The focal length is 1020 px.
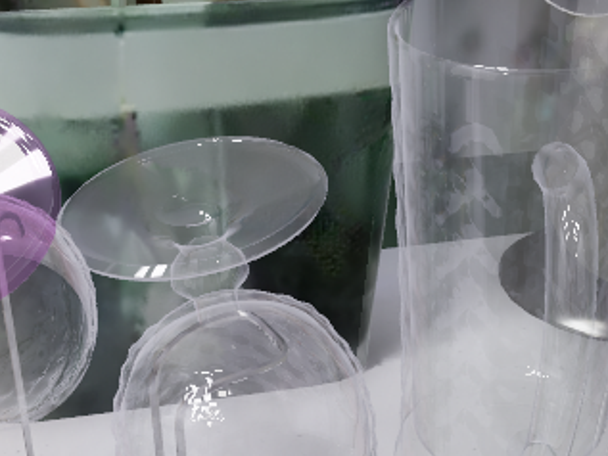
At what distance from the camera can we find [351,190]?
31.9 cm

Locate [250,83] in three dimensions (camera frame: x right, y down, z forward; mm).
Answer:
(-15, -41, 295)

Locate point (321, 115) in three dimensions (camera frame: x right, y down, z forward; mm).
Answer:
(5, -33, 304)

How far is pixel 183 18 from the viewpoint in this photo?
0.282 metres

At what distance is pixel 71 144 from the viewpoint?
0.292 m

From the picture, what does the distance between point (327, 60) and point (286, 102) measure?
0.056ft

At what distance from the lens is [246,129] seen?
30.1 cm

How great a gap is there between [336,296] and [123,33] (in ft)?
0.362

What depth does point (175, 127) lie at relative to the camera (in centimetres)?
29.6

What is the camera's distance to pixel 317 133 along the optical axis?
12.06 inches

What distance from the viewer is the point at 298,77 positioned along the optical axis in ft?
0.974

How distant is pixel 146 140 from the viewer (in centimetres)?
29.6
